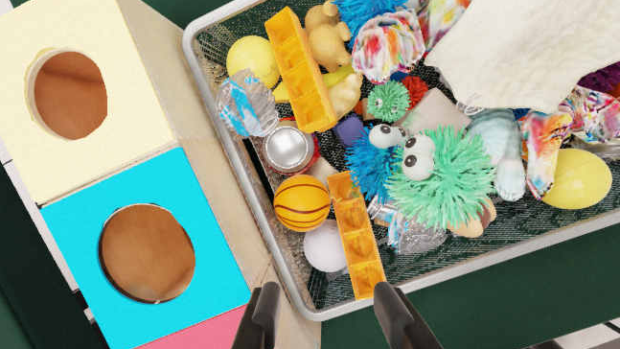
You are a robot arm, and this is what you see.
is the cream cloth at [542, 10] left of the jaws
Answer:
no
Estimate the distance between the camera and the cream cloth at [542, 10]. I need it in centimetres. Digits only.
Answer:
22.4
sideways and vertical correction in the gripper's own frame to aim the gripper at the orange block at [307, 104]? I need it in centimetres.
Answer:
0.9 to the left, 12.2 up
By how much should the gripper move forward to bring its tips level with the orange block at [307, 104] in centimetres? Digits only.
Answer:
14.7
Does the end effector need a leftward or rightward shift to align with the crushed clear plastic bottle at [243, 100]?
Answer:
left
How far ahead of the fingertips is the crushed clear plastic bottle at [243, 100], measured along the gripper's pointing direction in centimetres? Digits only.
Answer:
13.0
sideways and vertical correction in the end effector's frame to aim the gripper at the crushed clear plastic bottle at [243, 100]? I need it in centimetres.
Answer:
6.9 to the left, 12.3 up
